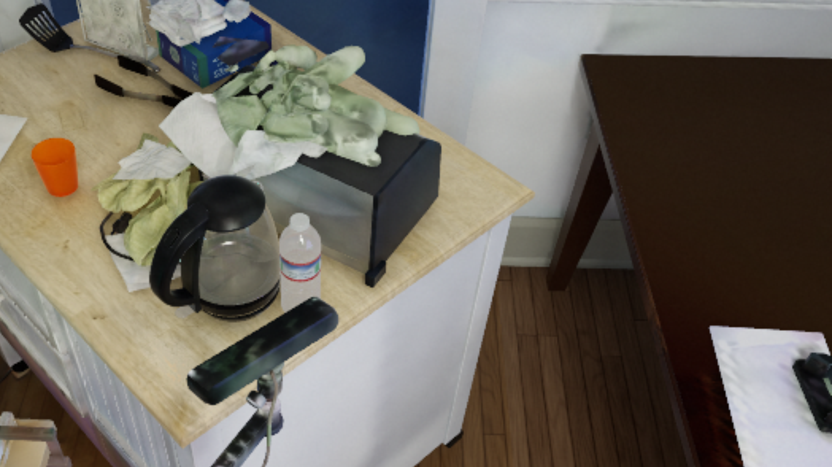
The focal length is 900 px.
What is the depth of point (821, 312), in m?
1.640
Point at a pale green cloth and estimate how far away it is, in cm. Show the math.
Pixel: (326, 110)
Opposite edges: (222, 86), (390, 110)
Span in pixels = sqrt((390 - 222)**2 + (110 - 86)**2) = 170 px
Actual span ~ 28.2 cm
Depth = focal length * actual span / span in pixels = 900 * 28.2 / 170 = 149.3 cm
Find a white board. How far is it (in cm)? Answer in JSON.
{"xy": [767, 450], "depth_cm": 145.2}
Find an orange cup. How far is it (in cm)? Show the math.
Pixel: (46, 159)
Opposite edges: (54, 138), (54, 196)
Span in pixels = 196 - 138 = 58 px
Actual span ~ 10.3 cm
Depth = focal length * actual span / span in pixels = 900 * 10.3 / 58 = 159.8 cm
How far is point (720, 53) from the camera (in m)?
2.168
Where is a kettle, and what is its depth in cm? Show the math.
Pixel: (218, 239)
Opposite edges: (212, 178), (216, 314)
Span in pixels = sqrt((216 - 212)**2 + (314 - 178)**2) = 136 px
Actual span ~ 21.5 cm
Depth = focal length * actual span / span in pixels = 900 * 21.5 / 136 = 142.3 cm
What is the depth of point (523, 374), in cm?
247.4
